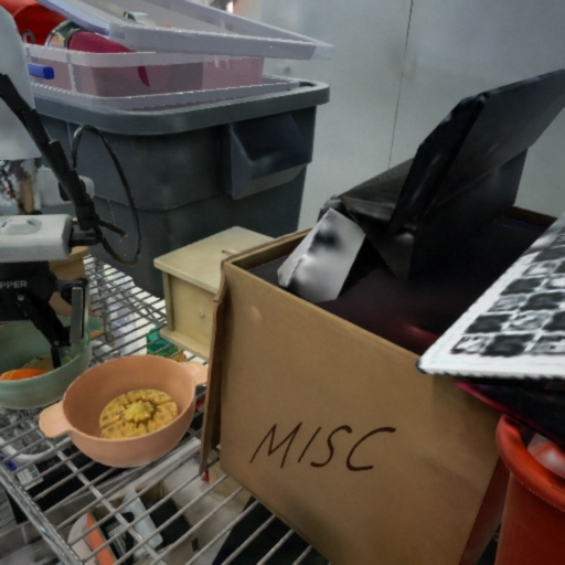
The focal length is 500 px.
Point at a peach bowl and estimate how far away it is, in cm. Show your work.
Location: (85, 411)
Edges: (60, 400), (192, 419)
Apparent size = √((192 − 60)² + (419 − 400)²) = 133 px
True size ≈ 11.9 cm
Depth = focal length × true size / apparent size = 500 × 11.9 / 133 = 44.7 cm
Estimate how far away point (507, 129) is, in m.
0.349
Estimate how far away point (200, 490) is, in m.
0.927
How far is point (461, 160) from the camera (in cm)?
32.2
